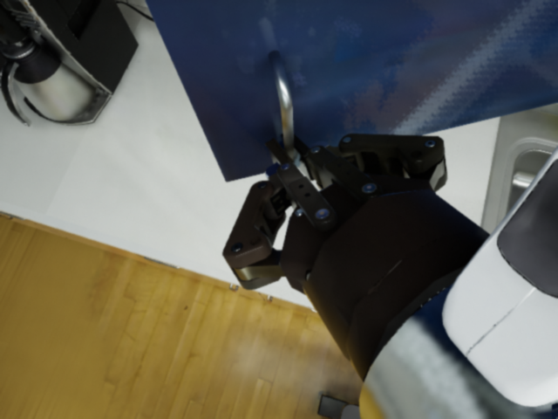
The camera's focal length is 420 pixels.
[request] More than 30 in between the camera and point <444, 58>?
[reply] no
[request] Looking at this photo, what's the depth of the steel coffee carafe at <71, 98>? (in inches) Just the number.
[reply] 38.4
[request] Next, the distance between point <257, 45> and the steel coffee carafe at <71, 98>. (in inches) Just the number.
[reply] 36.0
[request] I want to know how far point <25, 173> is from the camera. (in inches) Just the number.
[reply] 39.5
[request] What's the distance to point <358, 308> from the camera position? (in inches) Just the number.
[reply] 5.6
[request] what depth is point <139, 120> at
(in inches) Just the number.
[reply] 40.7
